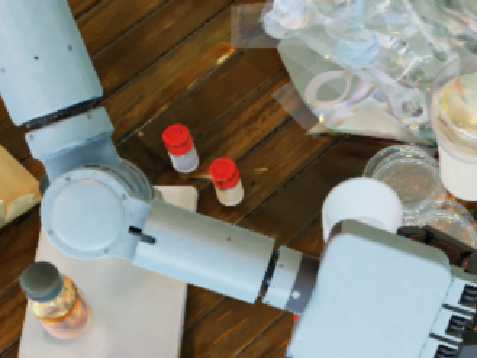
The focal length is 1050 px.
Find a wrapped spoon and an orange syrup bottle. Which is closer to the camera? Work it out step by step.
Wrapped spoon: at (393, 103), depth ≈ 105.0 cm
Orange syrup bottle: at (71, 306), depth ≈ 90.4 cm
Compare the depths: 90.4 < 105.0
Closer to the camera: orange syrup bottle
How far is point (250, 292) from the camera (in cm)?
72.1
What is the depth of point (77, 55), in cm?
72.6
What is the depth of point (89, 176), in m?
0.706
